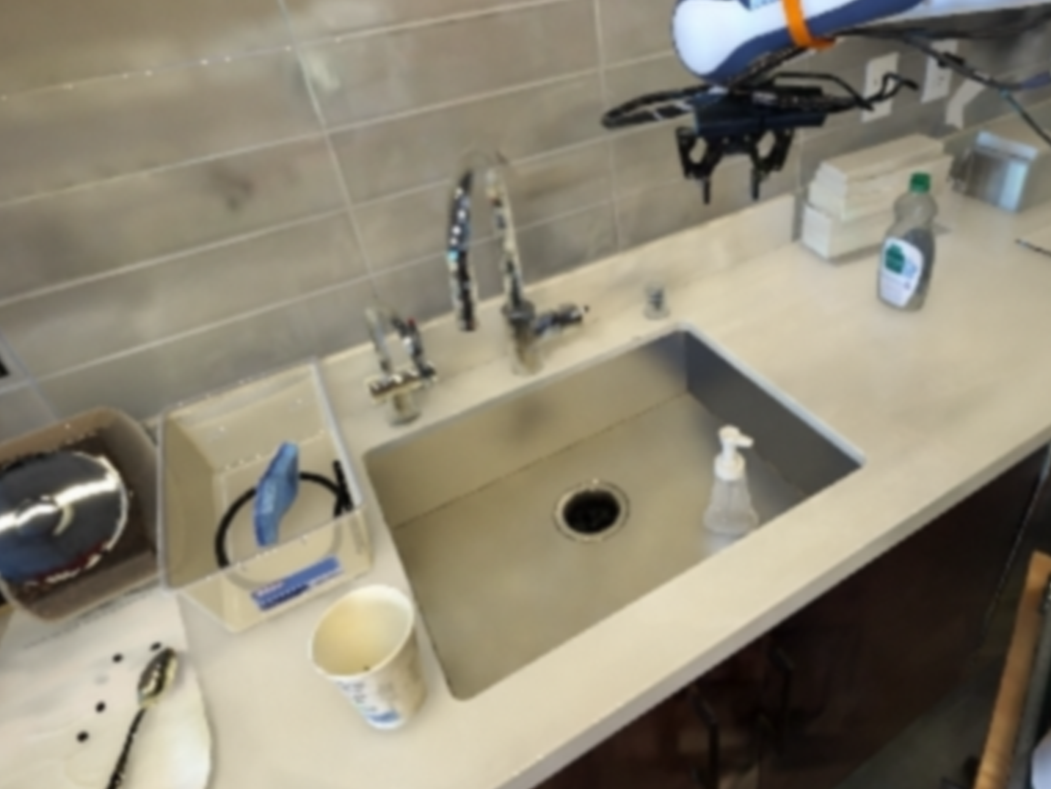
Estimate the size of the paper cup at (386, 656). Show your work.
Physical size ≈ 12.9 cm
Endpoints: (333, 604), (427, 697)
Apparent size = √((427 − 333)² + (697 − 604)²) = 132 px
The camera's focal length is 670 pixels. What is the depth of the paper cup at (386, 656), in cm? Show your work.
Distance from the camera = focal length × physical size / apparent size = 670 × 12.9 / 132 = 65.5 cm
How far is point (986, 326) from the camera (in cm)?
106.7
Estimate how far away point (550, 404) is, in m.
1.09
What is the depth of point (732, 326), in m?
1.12
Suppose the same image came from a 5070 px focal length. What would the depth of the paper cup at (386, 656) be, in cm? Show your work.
Distance from the camera = focal length × physical size / apparent size = 5070 × 12.9 / 132 = 495.5 cm
